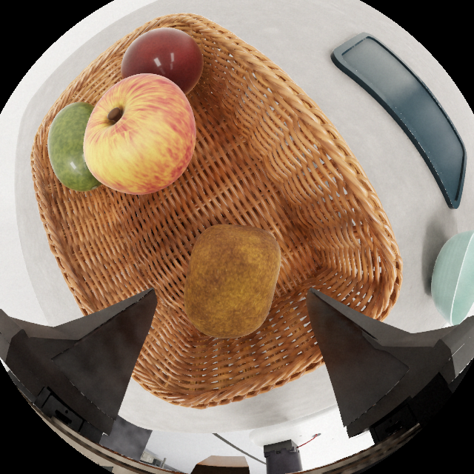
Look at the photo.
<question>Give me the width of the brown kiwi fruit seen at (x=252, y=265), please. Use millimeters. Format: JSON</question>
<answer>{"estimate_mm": 49}</answer>
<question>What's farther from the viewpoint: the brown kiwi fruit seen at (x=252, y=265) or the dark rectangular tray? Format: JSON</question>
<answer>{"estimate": "dark rectangular tray"}</answer>
